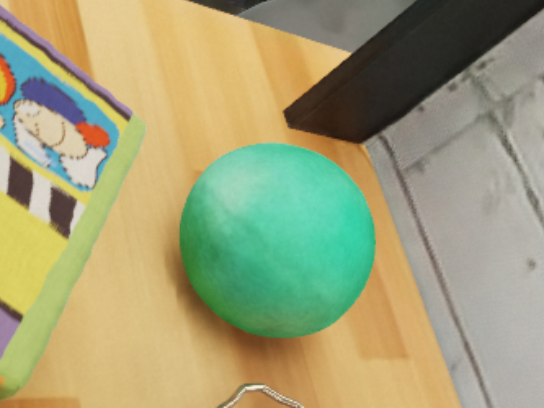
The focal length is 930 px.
estimated depth of the green ball @ <293, 237>:
27.3 centimetres
Euclidean distance the spot at pixel <507, 123> to the green ball @ <293, 237>:
14.0 centimetres
est. distance the spot at pixel <348, 188> to the spot at pixel <221, 144>:
8.7 centimetres
camera depth of the spot at pixel <348, 188>:
28.9 centimetres
the spot at pixel <507, 123> observed depth:
37.3 centimetres
3D dist the spot at pixel <490, 23> to the spot at pixel <92, 8>:
15.5 centimetres
